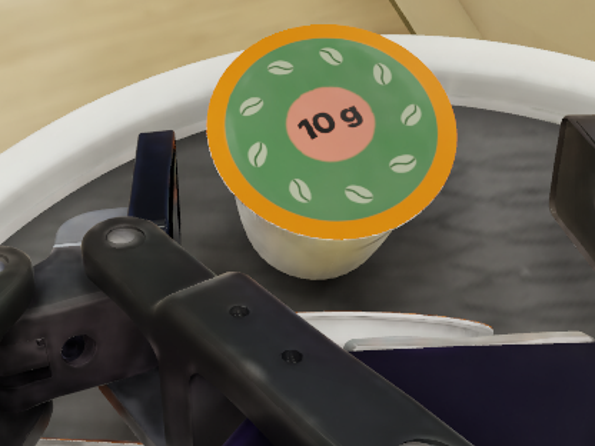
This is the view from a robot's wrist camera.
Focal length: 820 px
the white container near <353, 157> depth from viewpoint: 6.5 in
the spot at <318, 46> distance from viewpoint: 6.9 in
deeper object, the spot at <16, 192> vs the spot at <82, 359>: the spot at <16, 192>
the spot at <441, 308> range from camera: 7.9 in
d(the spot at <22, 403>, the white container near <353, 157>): 3.2 in
